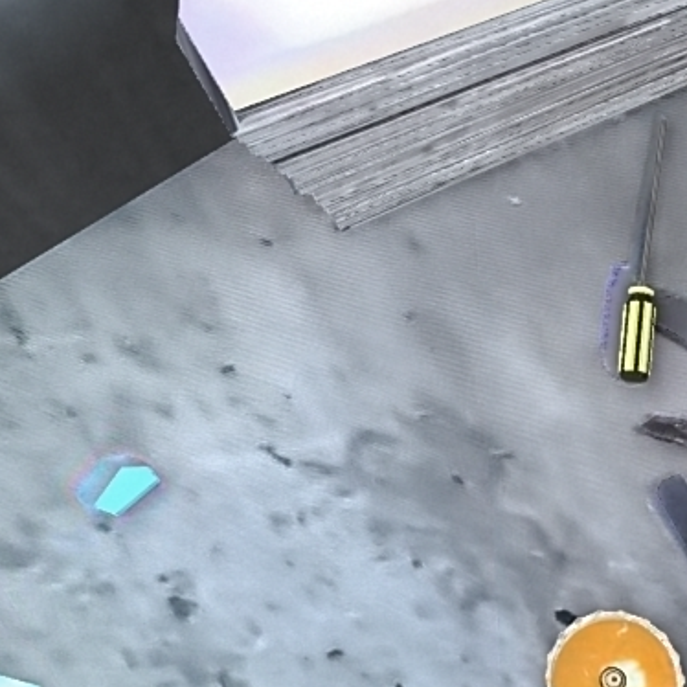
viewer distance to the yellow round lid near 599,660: 101.4 cm
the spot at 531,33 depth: 100.7 cm
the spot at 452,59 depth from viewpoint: 100.3 cm
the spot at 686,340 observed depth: 107.7 cm
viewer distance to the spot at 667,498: 104.5 cm
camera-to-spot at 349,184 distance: 109.3 cm
